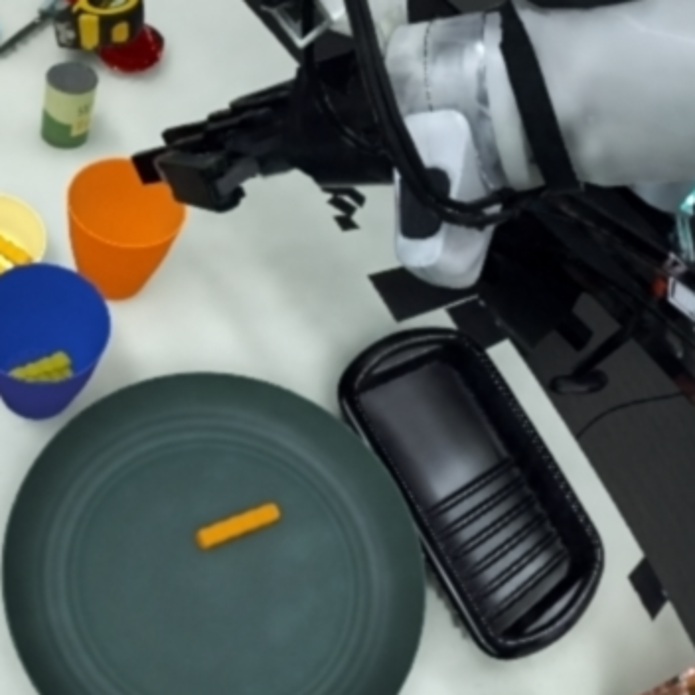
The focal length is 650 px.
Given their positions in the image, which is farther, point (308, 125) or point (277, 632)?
point (277, 632)

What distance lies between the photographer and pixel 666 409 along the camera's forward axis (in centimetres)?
194.7

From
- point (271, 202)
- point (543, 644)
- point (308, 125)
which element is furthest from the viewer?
point (271, 202)

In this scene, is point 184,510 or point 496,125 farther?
point 184,510

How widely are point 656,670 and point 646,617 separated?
4.9 centimetres

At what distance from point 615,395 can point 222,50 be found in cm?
161.4

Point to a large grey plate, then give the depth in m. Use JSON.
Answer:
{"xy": [230, 686], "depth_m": 0.329}

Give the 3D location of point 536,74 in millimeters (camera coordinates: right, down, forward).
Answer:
(80, -109, 240)

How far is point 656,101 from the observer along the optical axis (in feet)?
0.728

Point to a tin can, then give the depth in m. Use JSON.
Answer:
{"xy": [62, 95], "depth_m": 0.436}

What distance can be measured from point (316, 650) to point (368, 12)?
33.9 centimetres

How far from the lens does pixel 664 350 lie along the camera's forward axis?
0.641 metres

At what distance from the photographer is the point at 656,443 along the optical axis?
1.839 meters

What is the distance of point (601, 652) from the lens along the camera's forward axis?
17.93 inches

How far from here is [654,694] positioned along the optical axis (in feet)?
1.216

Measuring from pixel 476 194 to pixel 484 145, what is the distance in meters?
0.025

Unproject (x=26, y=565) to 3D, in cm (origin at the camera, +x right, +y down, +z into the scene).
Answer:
(-16.7, 12.1, 30.2)

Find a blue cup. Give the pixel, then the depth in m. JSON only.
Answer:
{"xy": [70, 312], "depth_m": 0.363}

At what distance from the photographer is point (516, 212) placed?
0.916 ft

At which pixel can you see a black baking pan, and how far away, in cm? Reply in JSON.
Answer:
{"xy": [528, 518], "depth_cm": 48.8}

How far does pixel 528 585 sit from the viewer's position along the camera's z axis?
454 millimetres
